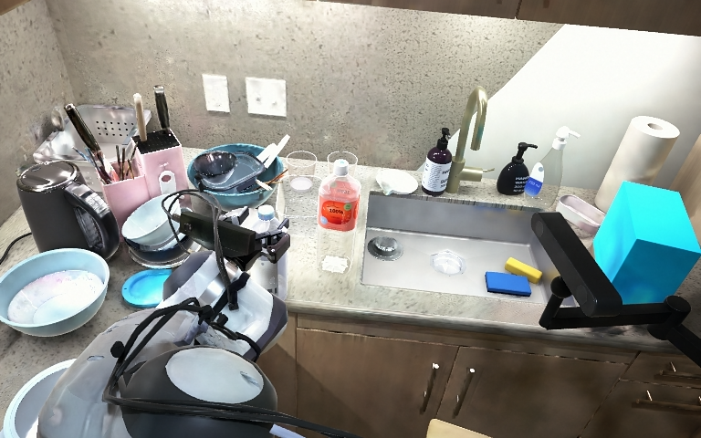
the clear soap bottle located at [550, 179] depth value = 1.44 m.
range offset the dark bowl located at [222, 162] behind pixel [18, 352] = 0.37 m.
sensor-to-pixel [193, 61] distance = 1.45 m.
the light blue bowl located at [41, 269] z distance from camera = 1.09 m.
